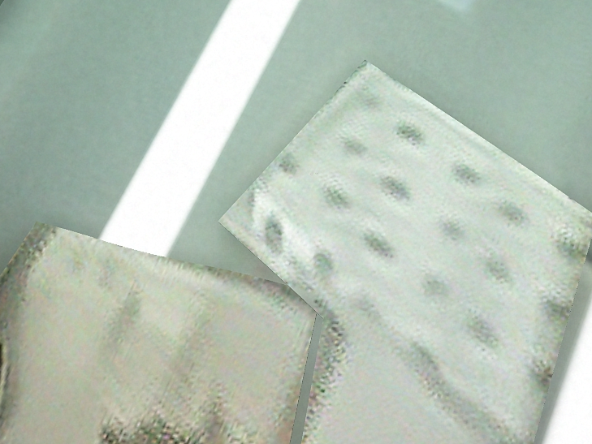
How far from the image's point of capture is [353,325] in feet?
1.27

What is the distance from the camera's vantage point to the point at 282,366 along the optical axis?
0.39 m

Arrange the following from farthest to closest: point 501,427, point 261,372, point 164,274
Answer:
point 164,274
point 261,372
point 501,427

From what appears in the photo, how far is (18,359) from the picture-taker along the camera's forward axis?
0.41m

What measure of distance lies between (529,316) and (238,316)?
0.383 feet

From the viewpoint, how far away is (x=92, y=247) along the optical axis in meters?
0.42

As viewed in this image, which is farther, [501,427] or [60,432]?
[60,432]

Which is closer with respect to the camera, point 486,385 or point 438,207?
point 486,385

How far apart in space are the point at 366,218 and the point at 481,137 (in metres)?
0.06

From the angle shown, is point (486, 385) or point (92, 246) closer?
point (486, 385)

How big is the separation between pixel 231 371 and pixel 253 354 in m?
0.01

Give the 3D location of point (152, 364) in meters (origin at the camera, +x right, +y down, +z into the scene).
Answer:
(-0.059, 0.058, 0.395)

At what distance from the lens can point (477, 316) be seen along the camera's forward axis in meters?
0.38

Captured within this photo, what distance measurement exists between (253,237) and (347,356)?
6.8cm

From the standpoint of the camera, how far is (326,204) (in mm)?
415

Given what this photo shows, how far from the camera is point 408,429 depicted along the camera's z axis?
1.198 feet

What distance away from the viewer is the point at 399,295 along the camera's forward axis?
1.278ft

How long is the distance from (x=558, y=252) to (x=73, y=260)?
0.21 m

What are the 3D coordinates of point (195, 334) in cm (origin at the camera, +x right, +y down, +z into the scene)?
(-4.2, 4.7, 39.8)

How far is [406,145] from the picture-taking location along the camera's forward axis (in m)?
0.42

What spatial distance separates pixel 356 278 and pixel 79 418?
0.412 feet

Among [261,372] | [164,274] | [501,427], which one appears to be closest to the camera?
[501,427]

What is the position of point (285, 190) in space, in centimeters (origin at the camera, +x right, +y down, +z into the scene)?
(-0.5, -1.4, 42.2)
